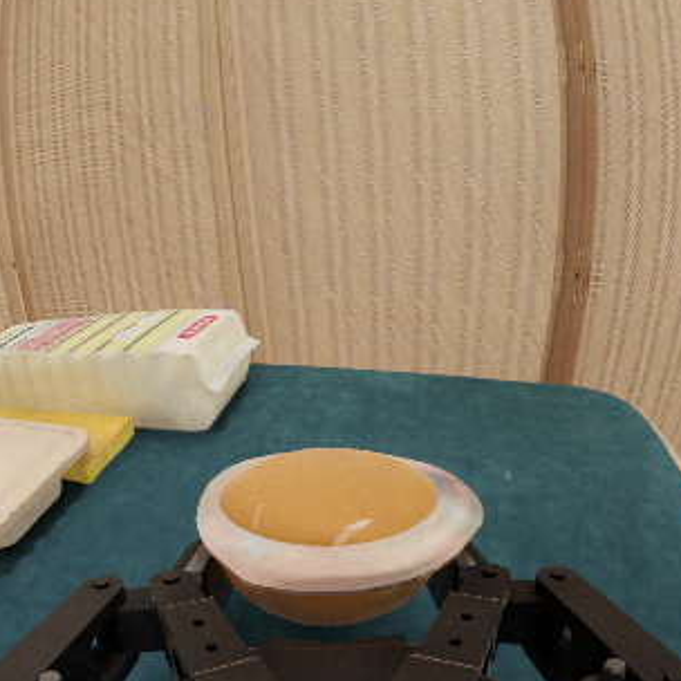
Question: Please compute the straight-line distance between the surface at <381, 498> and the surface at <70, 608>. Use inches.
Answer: Roughly 3.4 inches.

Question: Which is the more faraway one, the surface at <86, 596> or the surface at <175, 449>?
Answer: The surface at <175, 449>.

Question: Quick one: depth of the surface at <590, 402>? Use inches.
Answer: Roughly 13.9 inches.

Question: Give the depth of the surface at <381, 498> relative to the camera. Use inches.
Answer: Roughly 4.3 inches.

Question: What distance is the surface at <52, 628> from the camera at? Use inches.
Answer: Roughly 2.5 inches.

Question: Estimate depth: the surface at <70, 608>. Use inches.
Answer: Roughly 2.9 inches.

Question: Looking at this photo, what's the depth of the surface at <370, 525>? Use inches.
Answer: Roughly 3.9 inches.

